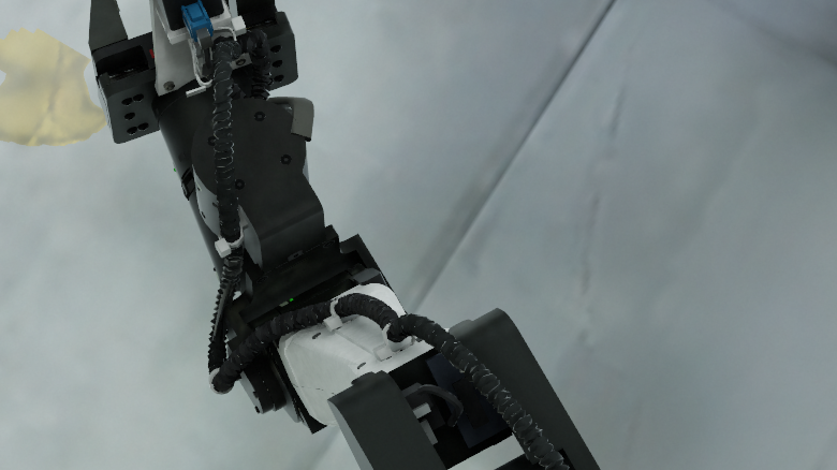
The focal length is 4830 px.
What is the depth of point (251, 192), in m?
2.359
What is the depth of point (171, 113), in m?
2.464
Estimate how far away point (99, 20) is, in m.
2.473
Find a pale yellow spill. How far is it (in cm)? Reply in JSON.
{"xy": [37, 96], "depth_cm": 269.6}
